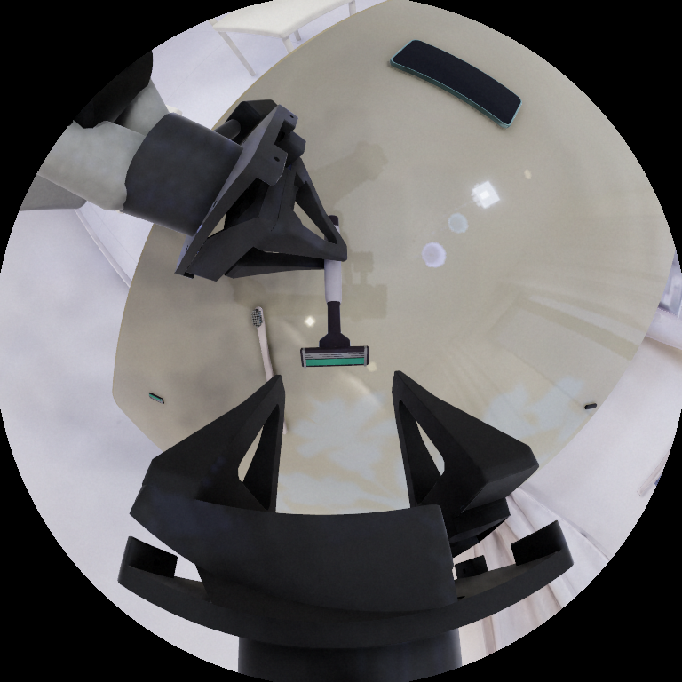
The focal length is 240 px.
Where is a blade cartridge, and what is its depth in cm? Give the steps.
Position in the image: (328, 355)
Endpoints: (301, 357), (369, 355)
Size in the image = sqrt((369 - 301)**2 + (357 - 355)**2) = 68 px
True size ~ 3.9 cm
Distance = focal length * true size / size in the image = 240 * 3.9 / 68 = 13.8 cm
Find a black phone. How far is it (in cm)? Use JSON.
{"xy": [495, 119], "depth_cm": 15.3}
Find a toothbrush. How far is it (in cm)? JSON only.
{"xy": [257, 322], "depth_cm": 25.3}
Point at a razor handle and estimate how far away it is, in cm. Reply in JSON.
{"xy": [330, 269], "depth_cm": 16.0}
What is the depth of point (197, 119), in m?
0.727
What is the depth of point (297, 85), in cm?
16.7
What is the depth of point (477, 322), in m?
0.245
